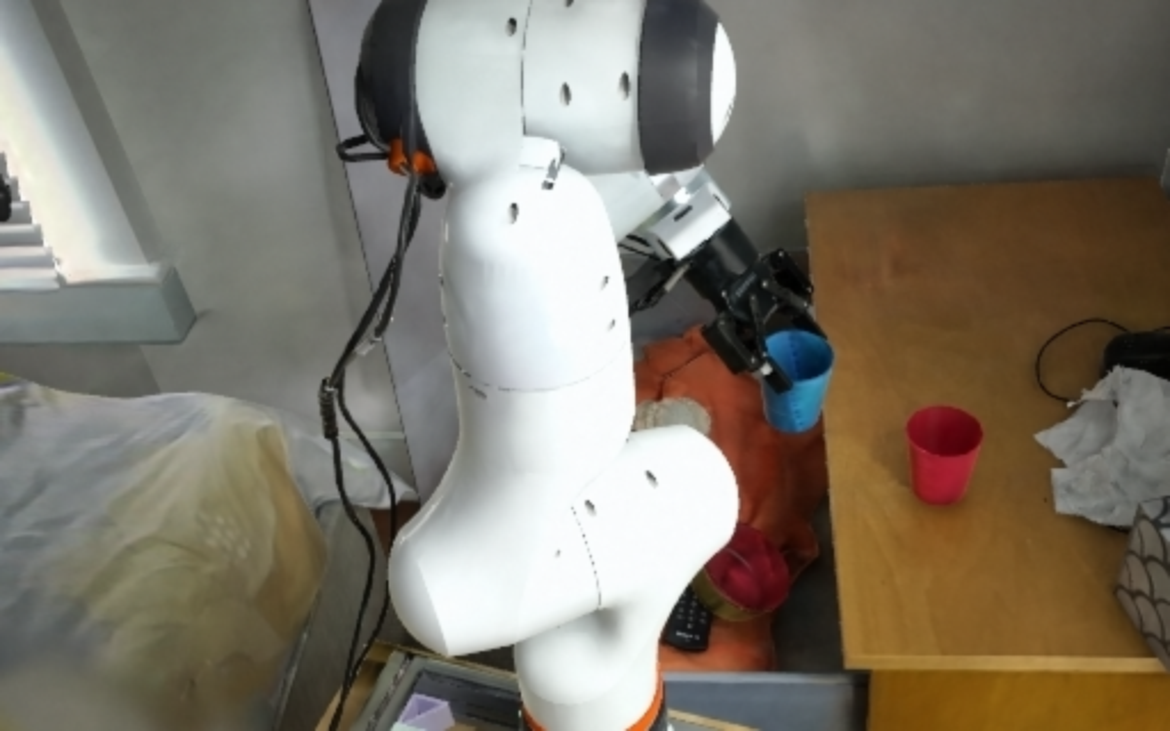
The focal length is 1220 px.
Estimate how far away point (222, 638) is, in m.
1.52
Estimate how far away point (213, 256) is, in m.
2.09
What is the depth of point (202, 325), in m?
2.21
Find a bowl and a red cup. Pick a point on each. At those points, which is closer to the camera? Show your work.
Bowl: pixel (704, 592), depth: about 143.5 cm
Red cup: pixel (938, 435), depth: about 130.4 cm
Compare the depths: 130.4 < 143.5
Answer: red cup
